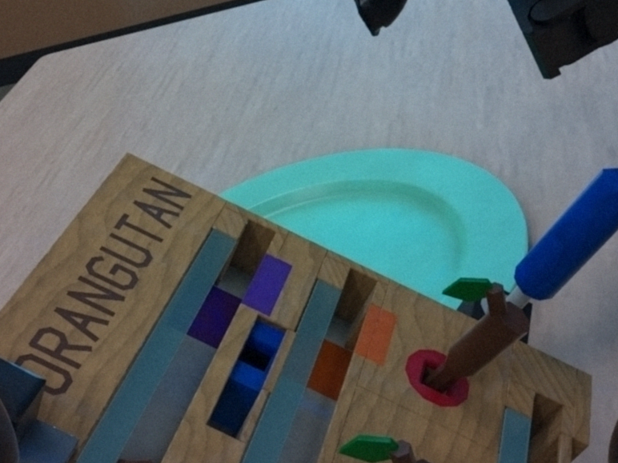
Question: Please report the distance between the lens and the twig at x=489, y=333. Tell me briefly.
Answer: It's about 0.266 metres away.

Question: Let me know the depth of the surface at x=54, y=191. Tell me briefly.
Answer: Approximately 0.736 metres.

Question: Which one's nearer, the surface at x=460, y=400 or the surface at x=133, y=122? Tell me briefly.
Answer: The surface at x=460, y=400 sits closer.

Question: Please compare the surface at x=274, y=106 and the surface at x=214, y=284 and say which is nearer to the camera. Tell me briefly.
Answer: The surface at x=214, y=284 is the nearer one.

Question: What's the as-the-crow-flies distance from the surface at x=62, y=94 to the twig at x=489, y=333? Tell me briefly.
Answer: They're about 0.752 metres apart.

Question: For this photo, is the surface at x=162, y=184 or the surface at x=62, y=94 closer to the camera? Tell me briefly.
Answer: Pretty sure it's the surface at x=162, y=184.

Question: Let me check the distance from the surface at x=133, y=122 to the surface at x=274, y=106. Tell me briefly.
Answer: Roughly 0.144 metres.

